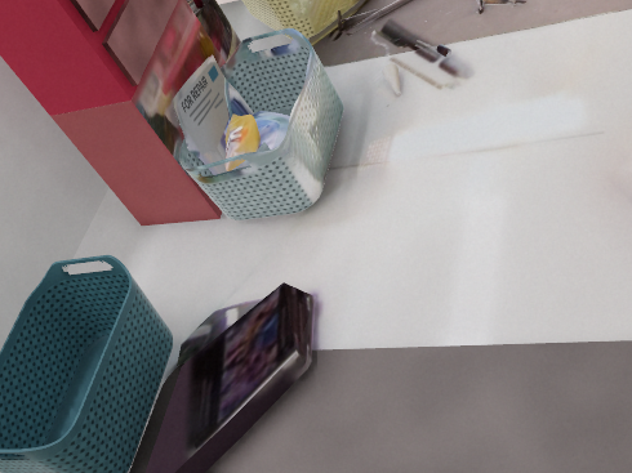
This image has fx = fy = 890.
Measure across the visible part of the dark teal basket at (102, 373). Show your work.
Real size ≈ 13.0 cm
Edges: (6, 339), (150, 411)
Apparent size = sqrt((150 - 6)^2 + (411 - 339)^2) = 161 px
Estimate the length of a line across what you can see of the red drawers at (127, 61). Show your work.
Real size ≈ 16.7 cm
Edges: (55, 122), (192, 9)
Apparent size = sqrt((192 - 55)^2 + (122 - 9)^2) = 178 px
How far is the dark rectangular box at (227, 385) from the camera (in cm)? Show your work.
Real size ≈ 17.2 cm
Edges: (147, 466), (315, 297)
Apparent size = sqrt((315 - 147)^2 + (466 - 297)^2) = 238 px
Distance from the camera = focal length * real size / apparent size = 890 * 17.2 / 238 = 64.3 cm
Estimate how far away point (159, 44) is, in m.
0.771
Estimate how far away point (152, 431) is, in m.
0.663
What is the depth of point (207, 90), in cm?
80.5
